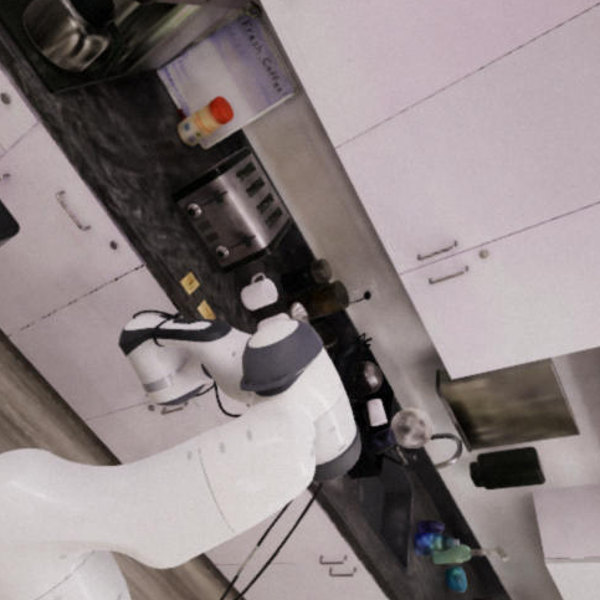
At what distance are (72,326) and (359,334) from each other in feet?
3.459

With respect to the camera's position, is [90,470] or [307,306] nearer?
[90,470]

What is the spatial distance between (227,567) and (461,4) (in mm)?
2104

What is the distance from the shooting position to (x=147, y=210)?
3.681 ft

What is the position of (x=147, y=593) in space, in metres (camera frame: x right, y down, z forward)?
(-0.600, 1.151, 1.715)

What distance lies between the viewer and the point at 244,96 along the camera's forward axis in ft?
4.509

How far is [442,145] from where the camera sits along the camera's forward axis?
1047mm

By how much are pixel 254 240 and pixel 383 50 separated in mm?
561

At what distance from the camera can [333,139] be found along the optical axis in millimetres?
1109

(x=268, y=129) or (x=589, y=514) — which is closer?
(x=268, y=129)

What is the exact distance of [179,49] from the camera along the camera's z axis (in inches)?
49.94

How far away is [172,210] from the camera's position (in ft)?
3.952

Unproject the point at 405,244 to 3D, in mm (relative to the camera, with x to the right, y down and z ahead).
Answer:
(291, -154, 1198)

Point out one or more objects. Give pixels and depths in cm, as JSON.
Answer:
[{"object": "cabinet door", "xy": [547, 164], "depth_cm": 100.7}, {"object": "blue soap bottle", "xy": [437, 544], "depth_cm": 178.2}, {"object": "wall cupboard door", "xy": [560, 263], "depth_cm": 111.2}]

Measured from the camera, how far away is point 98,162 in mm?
1034

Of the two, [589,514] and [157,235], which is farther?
[589,514]

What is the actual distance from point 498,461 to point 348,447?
5.287 ft

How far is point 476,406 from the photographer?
168.6cm
